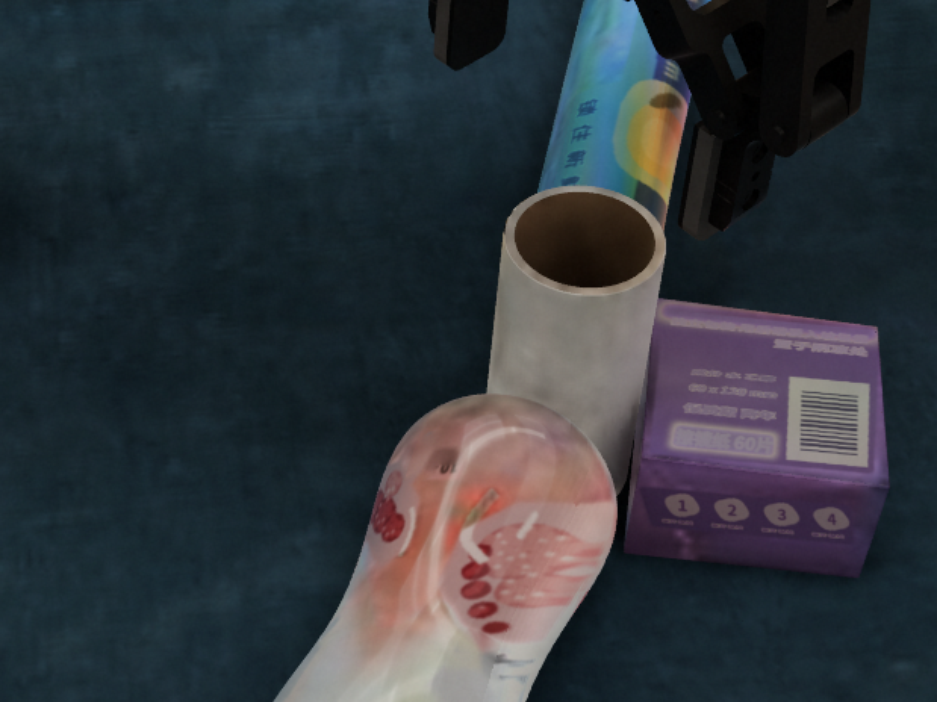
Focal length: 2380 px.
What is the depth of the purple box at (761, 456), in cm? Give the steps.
Physical span ≈ 7.9 cm
Endpoints: (750, 567), (777, 313)
Span in the image = sqrt((777 - 750)^2 + (567 - 313)^2) = 255 px
Distance = focal length * physical span / span in the image = 2380 * 7.9 / 255 = 73.7 cm
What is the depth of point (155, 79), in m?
0.875
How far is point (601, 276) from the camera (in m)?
0.713
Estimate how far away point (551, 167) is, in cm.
79.7
